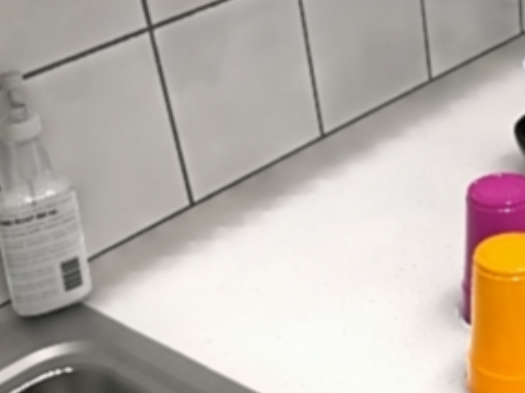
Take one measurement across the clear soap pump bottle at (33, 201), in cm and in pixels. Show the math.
True size ~ 22.3 cm
Edge pixels: (7, 70), (55, 309)
Apparent size = sqrt((55 - 7)**2 + (309 - 70)**2) = 244 px
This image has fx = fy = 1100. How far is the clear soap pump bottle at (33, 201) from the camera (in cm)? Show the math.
Distance from the camera = focal length * true size / apparent size = 1100 * 22.3 / 244 = 100.5 cm
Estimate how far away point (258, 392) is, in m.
0.89
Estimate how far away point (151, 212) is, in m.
1.16
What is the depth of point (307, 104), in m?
1.29
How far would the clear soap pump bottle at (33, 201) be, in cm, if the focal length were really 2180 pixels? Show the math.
Distance from the camera = focal length * true size / apparent size = 2180 * 22.3 / 244 = 199.2 cm
